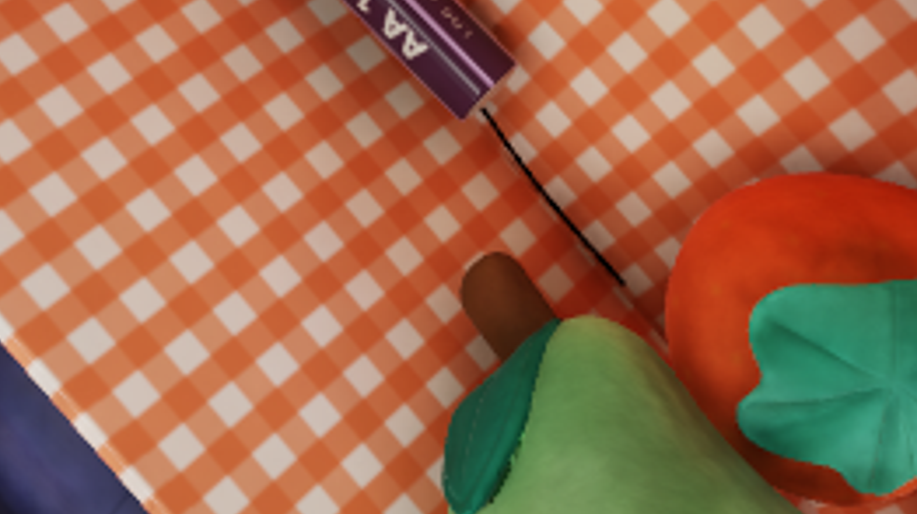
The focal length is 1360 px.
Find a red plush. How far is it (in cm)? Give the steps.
Pixel: (904, 291)
Edges: (797, 495), (880, 178)
Size in the image = √((880 − 797)² + (495 − 178)²) = 328 px
Real size ≈ 4.9 cm
Depth = focal length × real size / size in the image = 1360 × 4.9 / 328 = 20.3 cm
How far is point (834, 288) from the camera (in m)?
0.189
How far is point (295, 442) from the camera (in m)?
0.214
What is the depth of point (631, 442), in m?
0.189
